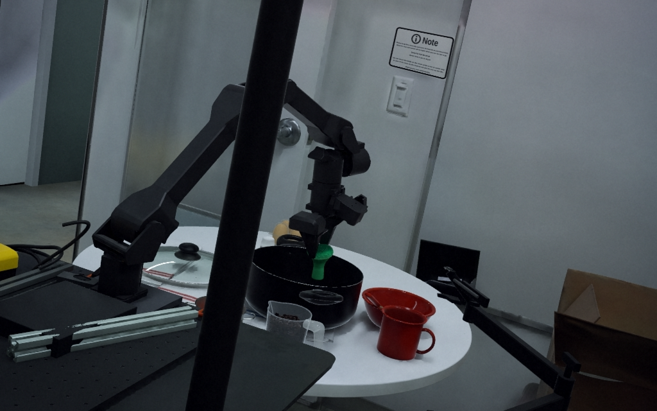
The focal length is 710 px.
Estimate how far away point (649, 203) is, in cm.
204.6
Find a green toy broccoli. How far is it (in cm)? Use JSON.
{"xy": [317, 272], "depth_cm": 144.4}
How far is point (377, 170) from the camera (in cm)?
240.5
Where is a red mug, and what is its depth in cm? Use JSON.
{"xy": [401, 337], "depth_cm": 136.0}
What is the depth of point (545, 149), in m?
2.15
